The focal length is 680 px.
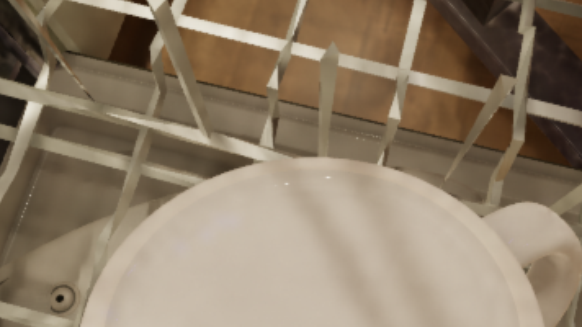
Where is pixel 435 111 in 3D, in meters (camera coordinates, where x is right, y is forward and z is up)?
(0.185, 0.860, 0.066)

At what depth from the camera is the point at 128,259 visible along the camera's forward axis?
0.426ft

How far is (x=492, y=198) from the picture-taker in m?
0.23

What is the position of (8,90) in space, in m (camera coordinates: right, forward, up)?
(-0.098, 0.243, 0.025)

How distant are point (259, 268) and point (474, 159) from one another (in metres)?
0.53

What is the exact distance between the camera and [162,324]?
0.398ft

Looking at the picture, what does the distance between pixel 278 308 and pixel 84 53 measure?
643 millimetres

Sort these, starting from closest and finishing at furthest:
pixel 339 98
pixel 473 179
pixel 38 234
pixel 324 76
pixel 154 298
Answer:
1. pixel 154 298
2. pixel 324 76
3. pixel 473 179
4. pixel 38 234
5. pixel 339 98

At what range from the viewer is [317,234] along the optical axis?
13.5 centimetres

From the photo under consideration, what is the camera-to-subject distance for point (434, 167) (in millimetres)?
610

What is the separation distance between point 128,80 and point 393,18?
0.39 metres

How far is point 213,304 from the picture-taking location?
0.407ft

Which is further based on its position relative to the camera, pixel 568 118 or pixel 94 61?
pixel 94 61

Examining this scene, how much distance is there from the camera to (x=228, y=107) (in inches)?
25.43

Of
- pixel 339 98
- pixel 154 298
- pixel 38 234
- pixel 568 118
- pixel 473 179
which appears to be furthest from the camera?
pixel 339 98

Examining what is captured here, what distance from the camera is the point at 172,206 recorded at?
13.9 cm

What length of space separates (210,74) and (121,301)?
78.2cm

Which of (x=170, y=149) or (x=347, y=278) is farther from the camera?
(x=170, y=149)

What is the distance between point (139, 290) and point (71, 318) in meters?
0.14

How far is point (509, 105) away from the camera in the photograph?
0.23 metres

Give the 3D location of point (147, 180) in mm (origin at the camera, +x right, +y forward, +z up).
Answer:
(-139, 670, -17)

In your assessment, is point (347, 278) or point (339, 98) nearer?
point (347, 278)

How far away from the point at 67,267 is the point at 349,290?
16.1 cm
